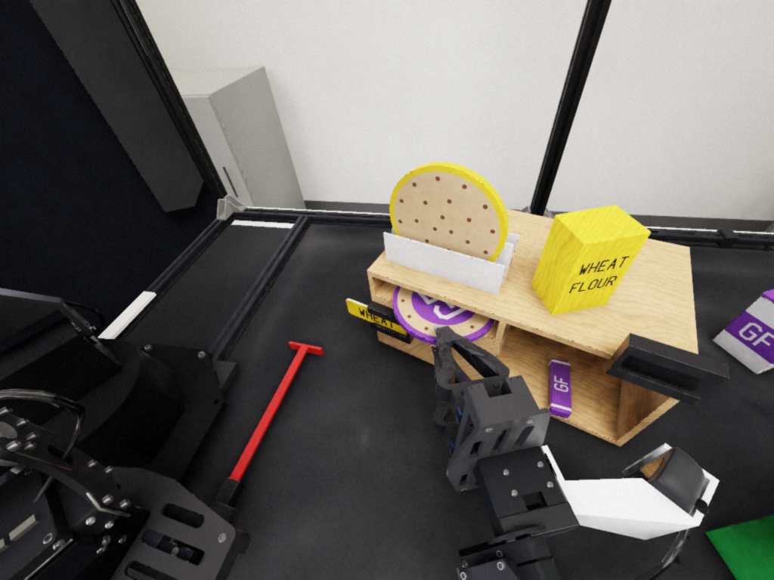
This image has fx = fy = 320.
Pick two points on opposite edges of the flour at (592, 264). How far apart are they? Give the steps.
True size ~ 6.7 cm
Edges: (548, 237), (619, 282)
Apparent size = sqrt((619 - 548)**2 + (282 - 237)**2) = 84 px
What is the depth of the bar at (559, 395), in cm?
35.9
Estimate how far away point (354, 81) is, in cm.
145.0
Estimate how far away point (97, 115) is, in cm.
45.6
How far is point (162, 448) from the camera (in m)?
0.326
